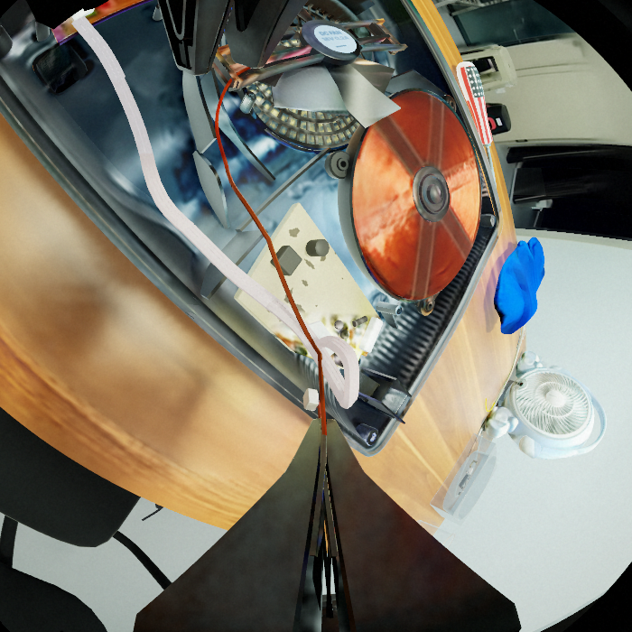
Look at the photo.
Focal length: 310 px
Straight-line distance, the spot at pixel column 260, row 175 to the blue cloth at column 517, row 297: 41 cm.
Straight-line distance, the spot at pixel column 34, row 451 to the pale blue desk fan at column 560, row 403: 95 cm.
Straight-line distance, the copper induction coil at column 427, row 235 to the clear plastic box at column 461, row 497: 48 cm.
